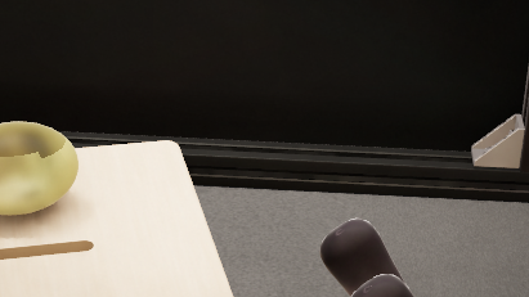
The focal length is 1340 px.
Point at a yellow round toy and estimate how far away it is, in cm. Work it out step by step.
Position in the image: (34, 178)
Endpoints: (14, 122), (14, 214)
Size in pixels = 214 - 122 = 92 px
Real size ≈ 3.5 cm
Distance = focal length * real size / size in pixels = 1340 * 3.5 / 92 = 51.0 cm
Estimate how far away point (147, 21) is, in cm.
73.2
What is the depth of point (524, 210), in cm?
73.7
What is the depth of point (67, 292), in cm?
47.8
